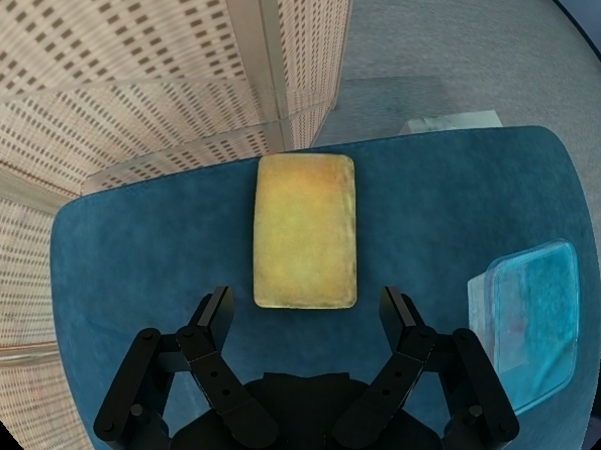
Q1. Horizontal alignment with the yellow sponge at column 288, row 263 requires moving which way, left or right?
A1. left

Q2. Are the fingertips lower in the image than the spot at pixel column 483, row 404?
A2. no

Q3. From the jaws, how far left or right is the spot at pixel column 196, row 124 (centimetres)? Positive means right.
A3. -17.4

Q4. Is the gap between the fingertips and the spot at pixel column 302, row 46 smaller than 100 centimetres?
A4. yes

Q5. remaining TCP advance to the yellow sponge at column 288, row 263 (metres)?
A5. 0.025

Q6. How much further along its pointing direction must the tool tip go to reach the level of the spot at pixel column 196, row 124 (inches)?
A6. 10.5

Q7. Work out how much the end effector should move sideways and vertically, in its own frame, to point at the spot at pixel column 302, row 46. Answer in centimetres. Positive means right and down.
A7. (-0.8, -24.6)

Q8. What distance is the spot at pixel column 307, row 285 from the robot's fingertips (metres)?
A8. 0.018

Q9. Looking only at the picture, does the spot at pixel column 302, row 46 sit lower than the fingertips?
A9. no

